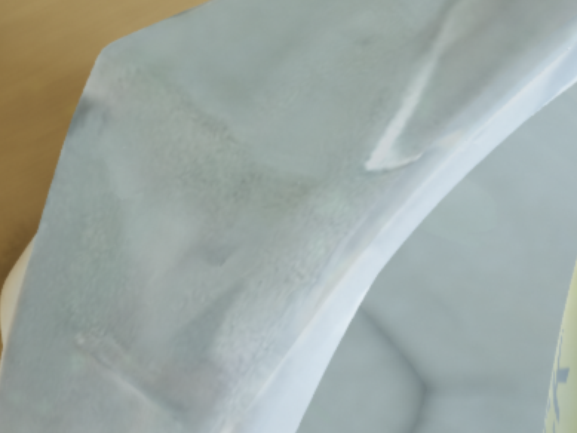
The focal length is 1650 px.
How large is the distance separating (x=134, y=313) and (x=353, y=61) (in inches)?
2.65

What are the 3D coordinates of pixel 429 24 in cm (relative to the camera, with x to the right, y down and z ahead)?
(2.8, -3.8, 33.0)

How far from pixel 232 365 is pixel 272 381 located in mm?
13

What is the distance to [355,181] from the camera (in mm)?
319

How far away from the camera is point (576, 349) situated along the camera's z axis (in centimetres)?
18.2

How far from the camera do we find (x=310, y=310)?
0.981ft

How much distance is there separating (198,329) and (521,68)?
0.079 metres

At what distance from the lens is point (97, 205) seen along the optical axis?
35.6 cm

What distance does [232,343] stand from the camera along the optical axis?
0.309m

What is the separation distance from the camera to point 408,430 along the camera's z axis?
2.160ft

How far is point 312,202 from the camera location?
32.2cm

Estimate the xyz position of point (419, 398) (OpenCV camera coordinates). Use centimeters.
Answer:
(5.2, 7.3, 65.9)

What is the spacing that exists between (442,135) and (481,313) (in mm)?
304

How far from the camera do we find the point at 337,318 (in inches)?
11.78

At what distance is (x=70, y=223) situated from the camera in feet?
1.178

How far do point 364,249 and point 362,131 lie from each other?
3.4 cm

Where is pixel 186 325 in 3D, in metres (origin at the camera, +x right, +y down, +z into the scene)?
(-0.020, 0.021, 0.319)
